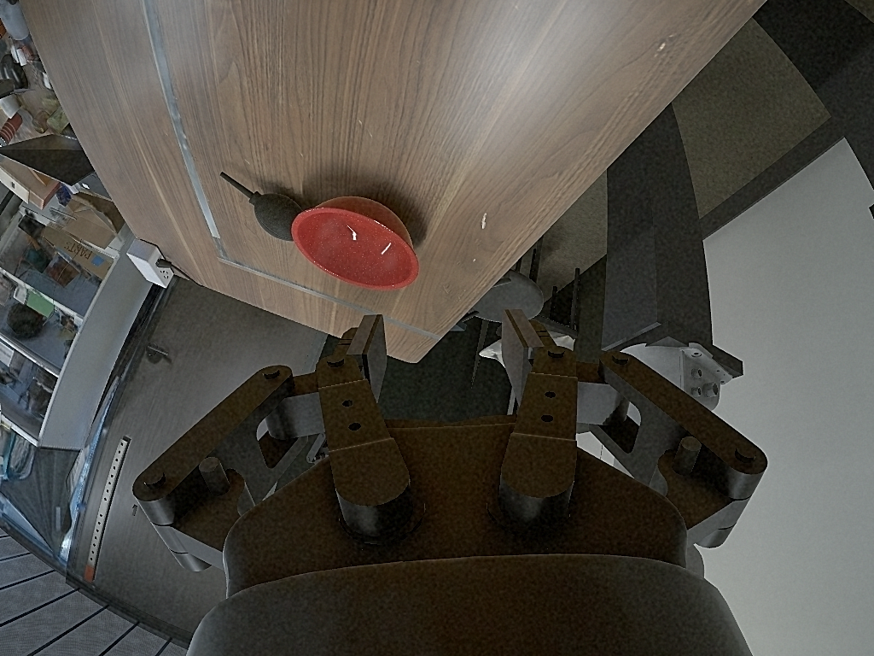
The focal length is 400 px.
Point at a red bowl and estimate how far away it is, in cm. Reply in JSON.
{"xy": [353, 225], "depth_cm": 50.1}
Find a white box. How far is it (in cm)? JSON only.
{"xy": [150, 258], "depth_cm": 71.4}
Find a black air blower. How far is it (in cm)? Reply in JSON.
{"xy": [271, 206], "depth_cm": 44.8}
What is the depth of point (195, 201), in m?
0.534
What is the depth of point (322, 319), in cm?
86.4
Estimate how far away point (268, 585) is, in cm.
2.9
